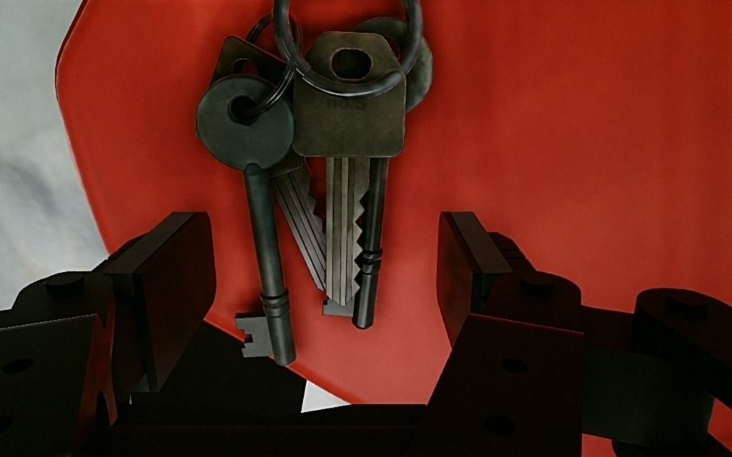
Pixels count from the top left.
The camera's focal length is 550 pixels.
I need to know which of the keys at 230,126 and the surface at 565,292 is farther from the camera.
1) the keys at 230,126
2) the surface at 565,292
1
Which is more close to camera, the surface at 224,295 or the surface at 718,389?
1) the surface at 718,389
2) the surface at 224,295
1
Between the surface at 718,389 and the keys at 230,126, what's the distance?
1) 7.7 inches
2) 15.7 inches
3) 31.9 inches
4) 3.8 inches
4
Estimate how far from the lens the surface at 91,226 is.
1) 52.4 inches
2) 24.0 inches
2
